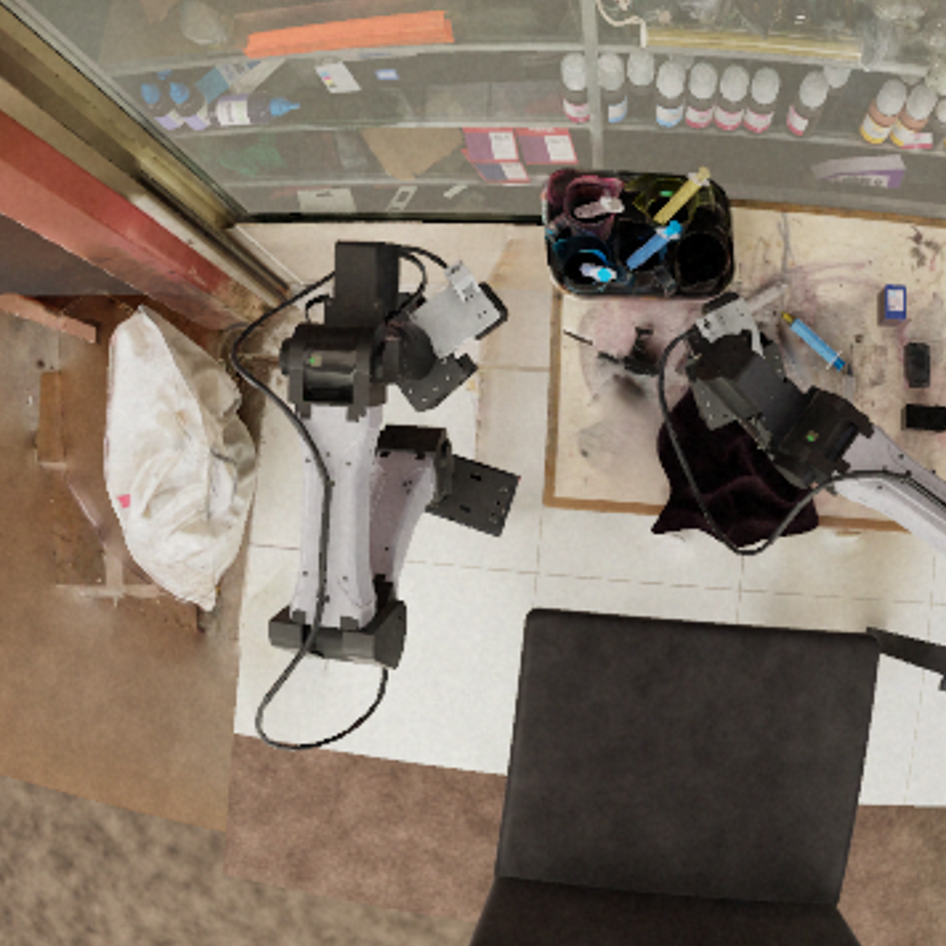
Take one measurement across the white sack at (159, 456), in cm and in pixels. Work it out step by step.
Real span ≈ 30.1 cm
Endpoints: (104, 454), (257, 462)
Apparent span = sqrt((257 - 104)^2 + (462 - 454)^2) = 153 px
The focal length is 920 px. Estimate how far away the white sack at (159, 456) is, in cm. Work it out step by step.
Distance from the camera = focal length * real span / apparent span = 920 * 30.1 / 153 = 181.0 cm
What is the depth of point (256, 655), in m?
1.890
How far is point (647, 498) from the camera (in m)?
1.065
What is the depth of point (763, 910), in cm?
112.7
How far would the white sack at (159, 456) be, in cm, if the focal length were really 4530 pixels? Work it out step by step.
Distance from the camera = focal length * real span / apparent span = 4530 * 30.1 / 153 = 891.2 cm
